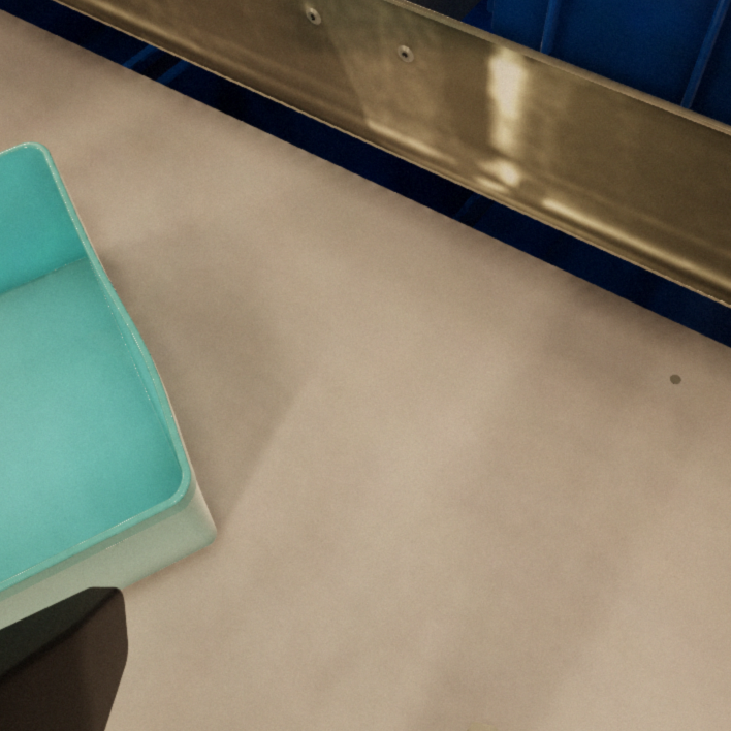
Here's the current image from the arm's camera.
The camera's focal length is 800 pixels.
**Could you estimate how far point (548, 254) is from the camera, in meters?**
Roughly 0.965 m.

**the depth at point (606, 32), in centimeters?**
The camera is 35.3 cm from point (606, 32).

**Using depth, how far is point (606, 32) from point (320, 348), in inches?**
Around 8.9 in.

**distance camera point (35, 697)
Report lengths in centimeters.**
I'd say 8.0 cm.

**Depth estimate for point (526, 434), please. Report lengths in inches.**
The camera is 17.5 in from point (526, 434).

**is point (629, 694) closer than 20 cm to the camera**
no

